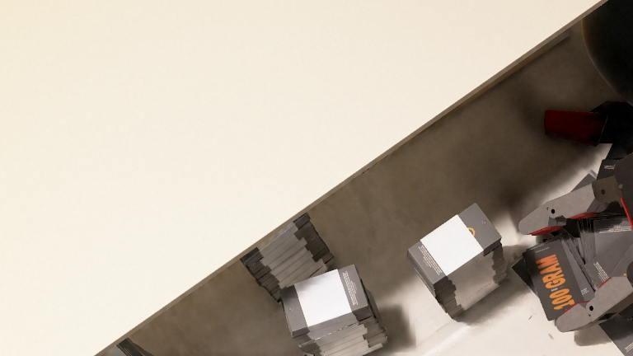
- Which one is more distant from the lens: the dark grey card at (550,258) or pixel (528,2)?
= dark grey card at (550,258)
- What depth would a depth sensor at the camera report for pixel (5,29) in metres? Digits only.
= 1.74
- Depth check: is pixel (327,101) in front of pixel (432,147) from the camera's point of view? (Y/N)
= Y
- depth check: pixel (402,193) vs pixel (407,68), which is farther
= pixel (402,193)
